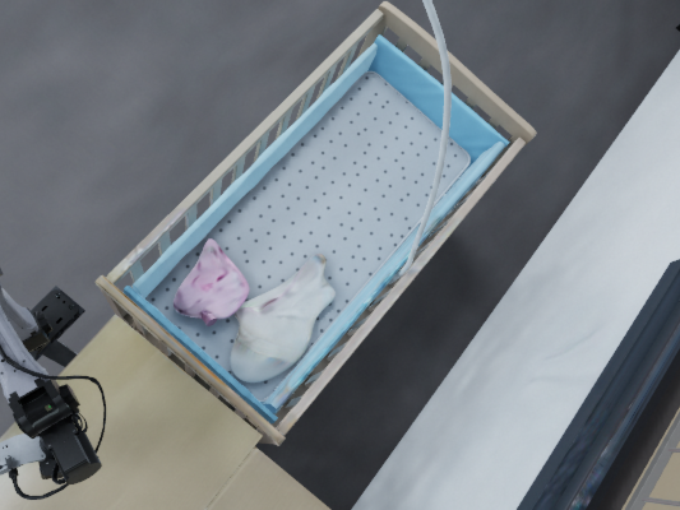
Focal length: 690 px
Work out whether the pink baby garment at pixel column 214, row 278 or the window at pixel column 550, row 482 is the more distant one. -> pink baby garment
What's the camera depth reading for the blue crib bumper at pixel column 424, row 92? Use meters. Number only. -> 1.92
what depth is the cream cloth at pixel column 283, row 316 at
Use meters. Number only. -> 1.72
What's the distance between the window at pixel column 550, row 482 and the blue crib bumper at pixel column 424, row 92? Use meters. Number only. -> 1.11
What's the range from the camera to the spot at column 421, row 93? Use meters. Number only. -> 1.93
